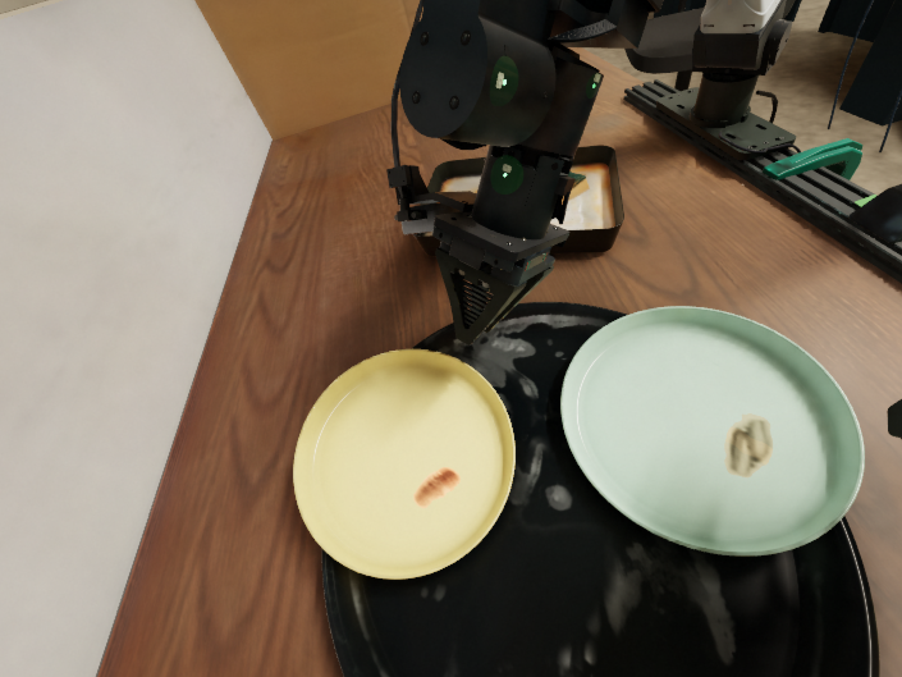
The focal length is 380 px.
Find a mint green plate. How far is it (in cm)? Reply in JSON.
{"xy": [728, 389], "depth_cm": 30.1}
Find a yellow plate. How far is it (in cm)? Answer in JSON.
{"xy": [390, 513], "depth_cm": 30.5}
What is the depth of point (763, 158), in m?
0.48
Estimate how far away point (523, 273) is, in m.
0.25
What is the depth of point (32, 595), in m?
0.27
